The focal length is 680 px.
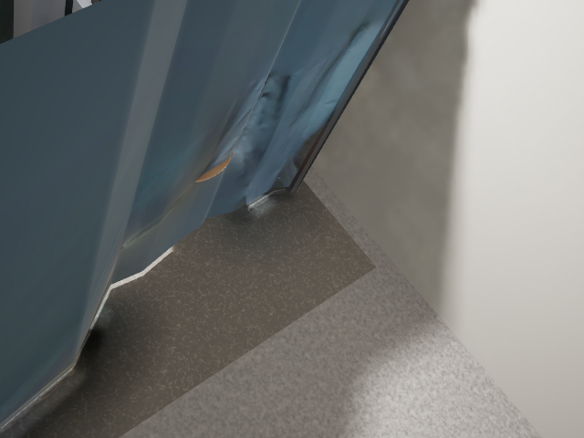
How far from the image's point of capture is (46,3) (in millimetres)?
2620

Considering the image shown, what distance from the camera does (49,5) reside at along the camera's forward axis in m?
2.64

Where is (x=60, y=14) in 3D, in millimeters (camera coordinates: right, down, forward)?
(-926, -820, 2710)

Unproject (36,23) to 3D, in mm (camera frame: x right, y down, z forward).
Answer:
(-1006, -772, 2670)

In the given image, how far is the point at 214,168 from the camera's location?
2.54 meters

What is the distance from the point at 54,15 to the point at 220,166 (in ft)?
3.03

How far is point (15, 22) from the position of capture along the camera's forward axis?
276.4cm

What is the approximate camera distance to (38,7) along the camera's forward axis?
261.3cm

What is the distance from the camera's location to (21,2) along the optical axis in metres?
2.65

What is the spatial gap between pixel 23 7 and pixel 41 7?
0.09 meters

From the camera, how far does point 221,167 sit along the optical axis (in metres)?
2.55

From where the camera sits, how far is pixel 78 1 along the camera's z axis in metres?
2.29

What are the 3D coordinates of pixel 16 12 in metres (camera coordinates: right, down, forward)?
(-1.105, -0.830, 2.718)

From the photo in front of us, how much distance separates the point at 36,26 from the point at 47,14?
0.234 ft

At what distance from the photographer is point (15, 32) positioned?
280.4cm
